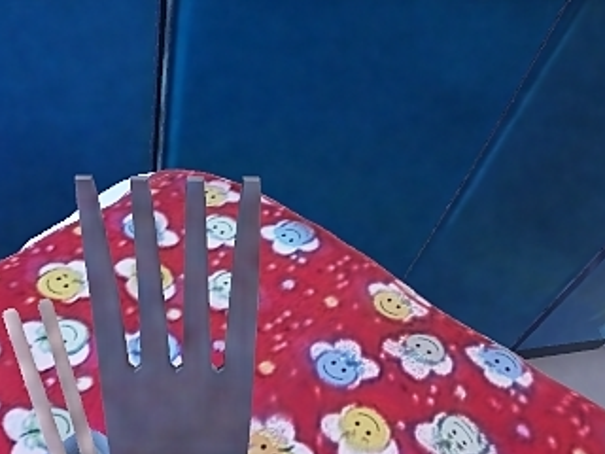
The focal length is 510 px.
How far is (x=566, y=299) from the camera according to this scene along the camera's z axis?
1.23 meters

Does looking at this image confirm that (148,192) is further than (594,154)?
No

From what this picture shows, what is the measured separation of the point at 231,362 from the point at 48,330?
6.5 centimetres

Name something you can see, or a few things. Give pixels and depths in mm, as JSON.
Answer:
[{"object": "metal fork", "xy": [150, 411], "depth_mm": 72}, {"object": "wooden chopstick", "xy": [82, 428], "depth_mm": 118}]

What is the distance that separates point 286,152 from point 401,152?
16.3cm

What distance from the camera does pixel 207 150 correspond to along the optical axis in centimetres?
63.6

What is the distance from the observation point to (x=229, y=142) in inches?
25.27

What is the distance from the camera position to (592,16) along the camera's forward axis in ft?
2.41

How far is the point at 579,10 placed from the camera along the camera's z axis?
72.1 cm

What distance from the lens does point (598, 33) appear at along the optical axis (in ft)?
2.48

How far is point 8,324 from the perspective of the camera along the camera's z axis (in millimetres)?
100

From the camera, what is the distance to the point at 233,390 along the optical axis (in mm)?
72

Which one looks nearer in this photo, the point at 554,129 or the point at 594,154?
the point at 554,129

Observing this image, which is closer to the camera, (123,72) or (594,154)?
(123,72)

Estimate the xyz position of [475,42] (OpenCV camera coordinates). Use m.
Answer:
(0.182, -0.199, 0.681)

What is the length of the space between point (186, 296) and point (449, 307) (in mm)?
1084

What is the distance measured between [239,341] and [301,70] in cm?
58.1

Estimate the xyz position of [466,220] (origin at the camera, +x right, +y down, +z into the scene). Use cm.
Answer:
(25.0, 0.0, 91.6)
